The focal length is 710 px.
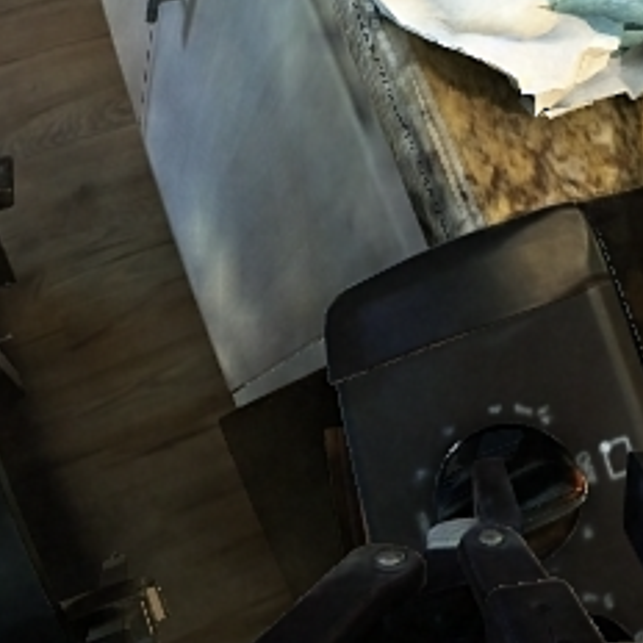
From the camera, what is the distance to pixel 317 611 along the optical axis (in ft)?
0.328

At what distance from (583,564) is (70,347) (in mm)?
923

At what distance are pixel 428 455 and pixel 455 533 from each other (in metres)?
0.116

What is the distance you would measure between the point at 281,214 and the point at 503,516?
1.406 feet

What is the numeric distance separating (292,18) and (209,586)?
2.791 ft

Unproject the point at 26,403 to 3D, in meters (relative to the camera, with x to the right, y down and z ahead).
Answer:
(-0.442, 0.109, 0.992)

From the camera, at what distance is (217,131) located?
62.6 cm

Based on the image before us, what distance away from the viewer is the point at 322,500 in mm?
490

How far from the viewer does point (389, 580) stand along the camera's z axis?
107 mm

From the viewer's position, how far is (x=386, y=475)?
24.8cm

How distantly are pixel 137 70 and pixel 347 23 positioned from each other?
706mm

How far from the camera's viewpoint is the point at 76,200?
1.068 meters

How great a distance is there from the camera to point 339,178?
0.418 m

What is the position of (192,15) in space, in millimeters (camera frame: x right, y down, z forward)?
(-122, -274, 594)

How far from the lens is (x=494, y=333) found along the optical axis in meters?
0.243

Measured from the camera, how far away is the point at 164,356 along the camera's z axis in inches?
41.84

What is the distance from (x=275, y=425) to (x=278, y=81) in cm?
25.5

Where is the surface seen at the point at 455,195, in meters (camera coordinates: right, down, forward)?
(0.048, -0.047, 0.253)
